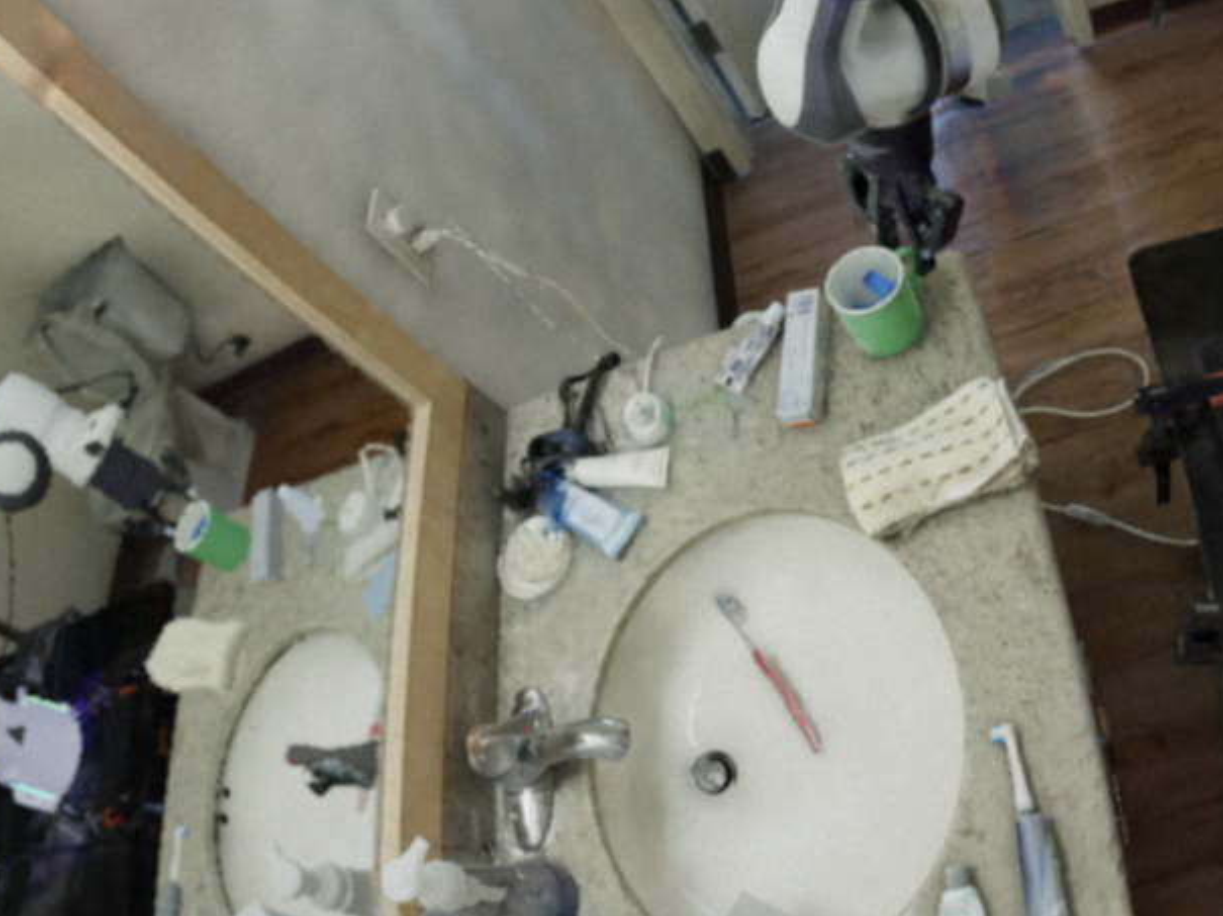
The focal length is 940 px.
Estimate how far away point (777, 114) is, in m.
0.621
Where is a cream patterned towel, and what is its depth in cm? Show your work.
Position in the image: (951, 462)
Edges: (849, 500), (1022, 419)
Apparent size = √((1022 - 849)² + (500 - 419)²) = 191 px
Actual size ≈ 16.1 cm
Depth = focal length · actual size / apparent size = 940 · 16.1 / 191 = 79.2 cm
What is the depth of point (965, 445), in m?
0.768
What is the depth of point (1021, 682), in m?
0.682
